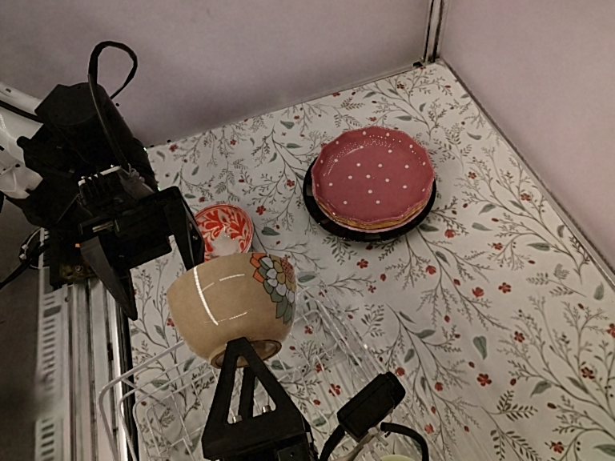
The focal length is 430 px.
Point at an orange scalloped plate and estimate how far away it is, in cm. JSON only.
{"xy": [351, 223], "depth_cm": 67.7}
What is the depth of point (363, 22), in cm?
86.8
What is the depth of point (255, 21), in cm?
80.0
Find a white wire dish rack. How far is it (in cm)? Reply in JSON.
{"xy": [99, 405], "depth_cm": 50.7}
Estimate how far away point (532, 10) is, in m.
0.651
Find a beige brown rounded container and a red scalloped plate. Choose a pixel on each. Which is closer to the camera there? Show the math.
Beige brown rounded container: pixel (207, 298), depth ≈ 33.9 cm
Red scalloped plate: pixel (389, 176), depth ≈ 71.5 cm
Compare the depths: 33.9 < 71.5
Answer: beige brown rounded container
